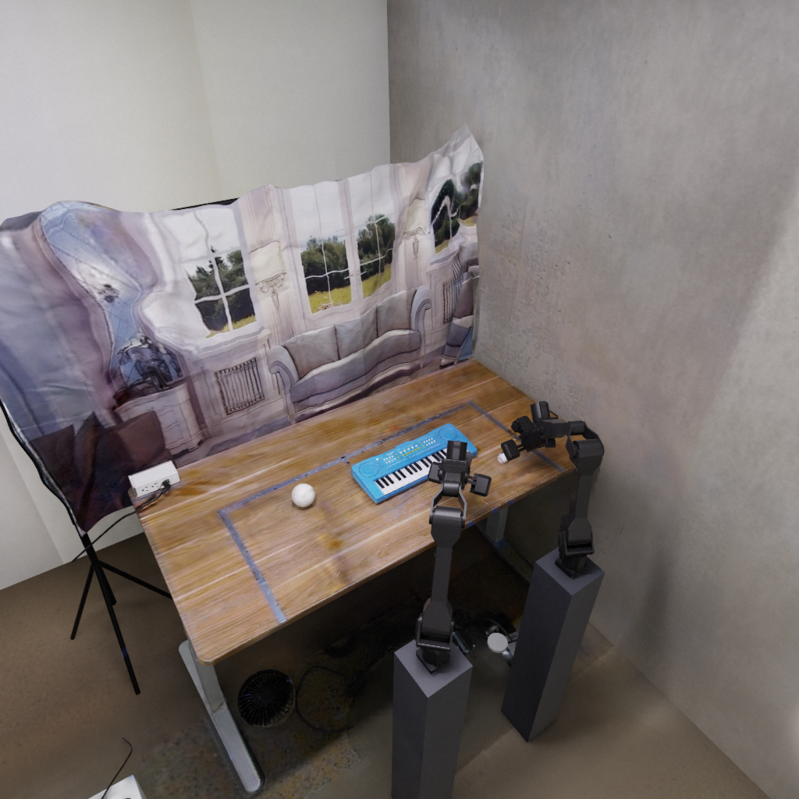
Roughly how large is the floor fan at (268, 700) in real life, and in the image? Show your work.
True span ~ 21.2 cm
Edge pixels: (241, 686), (291, 712)
Span in pixels = sqrt((291 - 241)**2 + (712 - 686)**2) = 56 px
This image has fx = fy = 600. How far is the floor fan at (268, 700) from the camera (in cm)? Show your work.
Depth = focal length * true span / span in pixels = 600 * 21.2 / 56 = 227.1 cm
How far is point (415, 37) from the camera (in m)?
2.299
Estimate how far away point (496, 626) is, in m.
2.496
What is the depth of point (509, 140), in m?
2.068
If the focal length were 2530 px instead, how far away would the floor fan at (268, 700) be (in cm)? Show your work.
Depth = focal length * true span / span in pixels = 2530 * 21.2 / 56 = 957.8 cm
